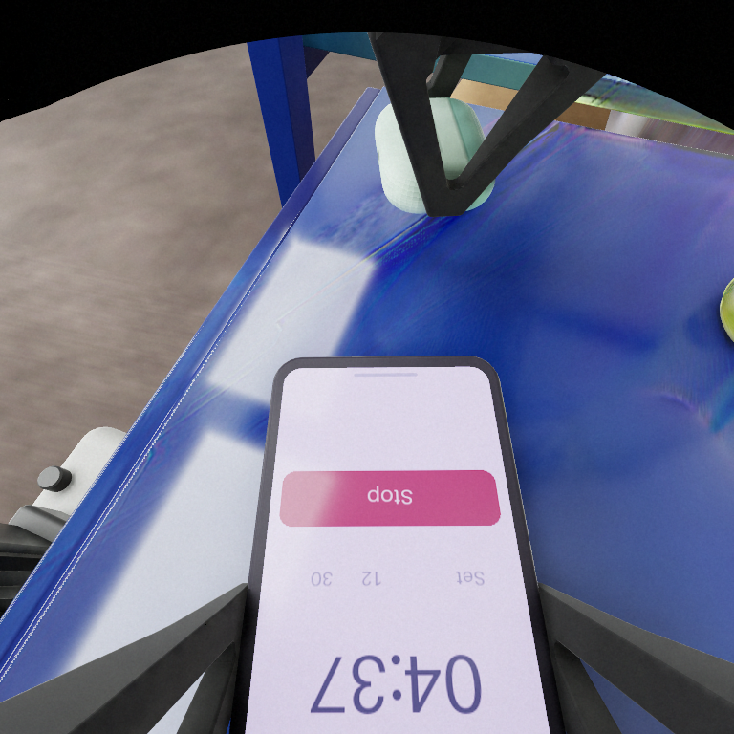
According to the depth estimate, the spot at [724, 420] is 6.7 inches from the camera.
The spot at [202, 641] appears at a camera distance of 3.1 inches.
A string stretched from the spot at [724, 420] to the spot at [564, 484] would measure 3.2 inches.
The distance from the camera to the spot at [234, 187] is 54.1 inches.
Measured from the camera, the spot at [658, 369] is 7.1 inches away.
